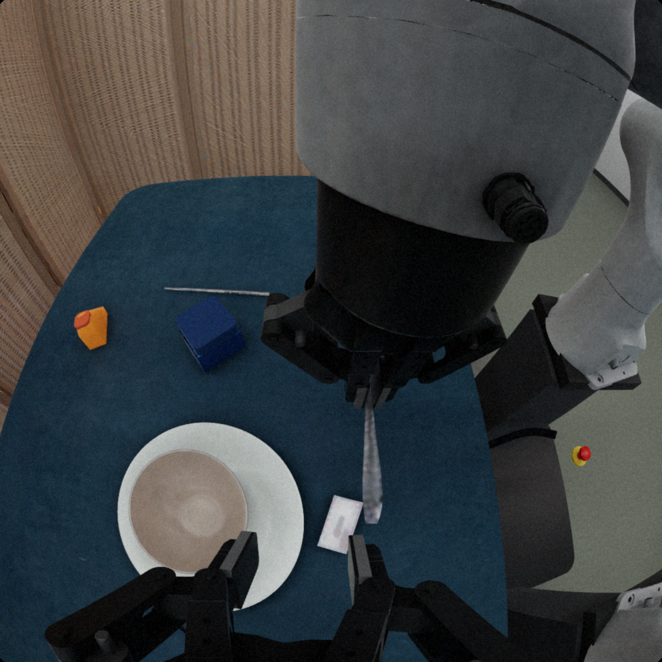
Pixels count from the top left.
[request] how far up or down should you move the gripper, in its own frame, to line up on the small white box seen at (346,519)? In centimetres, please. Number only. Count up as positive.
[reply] -6.6
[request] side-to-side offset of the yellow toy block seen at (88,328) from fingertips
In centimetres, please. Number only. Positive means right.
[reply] -32.9
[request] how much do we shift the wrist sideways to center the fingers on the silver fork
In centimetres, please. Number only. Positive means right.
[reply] +4.1
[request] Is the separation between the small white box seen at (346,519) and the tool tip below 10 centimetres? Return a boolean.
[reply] false
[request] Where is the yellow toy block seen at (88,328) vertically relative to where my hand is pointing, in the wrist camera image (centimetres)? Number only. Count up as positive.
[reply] +13.3
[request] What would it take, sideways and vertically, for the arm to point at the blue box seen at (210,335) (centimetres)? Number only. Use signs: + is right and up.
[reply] (-12.6, +12.3)
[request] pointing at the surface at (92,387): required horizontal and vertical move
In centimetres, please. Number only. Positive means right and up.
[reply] (-31.8, +5.1)
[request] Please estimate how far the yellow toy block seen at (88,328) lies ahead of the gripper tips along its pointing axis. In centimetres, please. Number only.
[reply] 22.5
